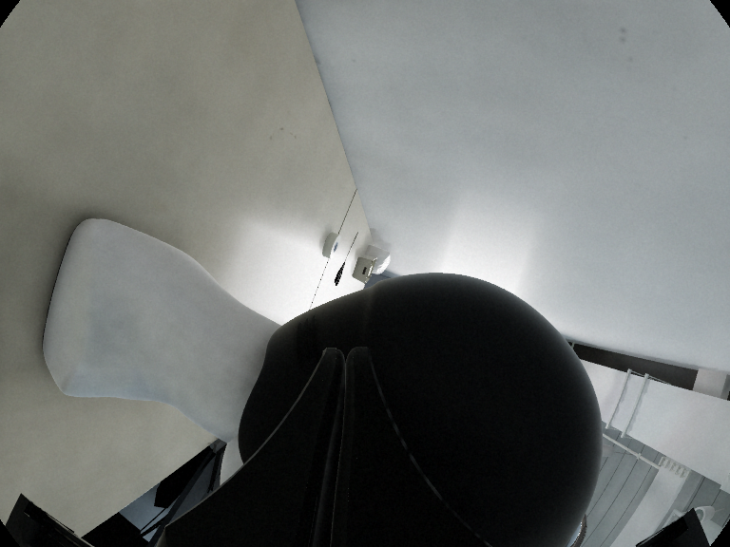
Input: Estimate the camera's range to the basket located at (361, 266). (in inches) Reply in plain English.
Output: The basket located at (361, 266) has a depth from the camera of 58.1 inches.
Input: Is the spot at pixel (517, 94) or is the spot at pixel (498, 222) the farther one from the camera? Reply in plain English.
Output: Checking the spot at pixel (517, 94) against the spot at pixel (498, 222), the farther from the camera turns out to be the spot at pixel (498, 222).
Input: How far is the spot at pixel (688, 216) from me, looking through this camera, in inches? Reply in plain English.
Output: The photo places the spot at pixel (688, 216) at a depth of 11.1 inches.
Input: closer to camera: the spot at pixel (116, 454) or the spot at pixel (530, 205)? Reply in plain English.
Output: In the depth comparison of the spot at pixel (116, 454) and the spot at pixel (530, 205), the closer one is the spot at pixel (116, 454).
Input: Need depth of the spot at pixel (390, 5) from the camera. (in inches) Reply in plain English.
Output: From where the picture was taken, the spot at pixel (390, 5) is about 9.1 inches away.
